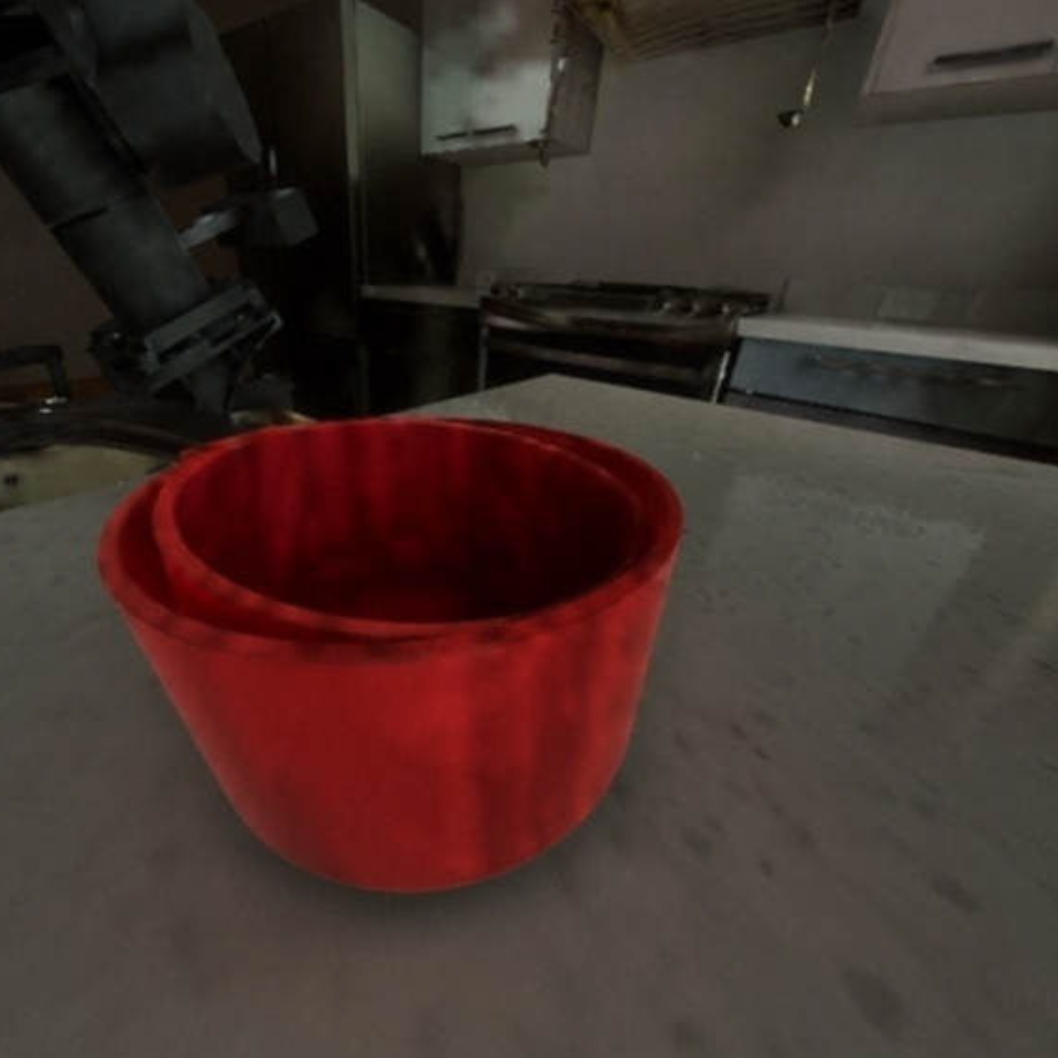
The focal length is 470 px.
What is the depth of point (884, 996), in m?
0.050
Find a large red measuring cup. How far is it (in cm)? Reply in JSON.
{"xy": [483, 795], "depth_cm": 4.3}
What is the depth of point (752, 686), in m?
0.088
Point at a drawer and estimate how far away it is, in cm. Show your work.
Location: (863, 388)
Edges: (933, 424), (940, 357)
Span in pixels = sqrt((940 - 933)^2 + (424 - 357)^2) = 67 px
Physical span: about 14.1 cm
Depth = focal length * physical span / span in pixels = 470 * 14.1 / 67 = 98.9 cm
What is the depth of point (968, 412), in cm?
99.3
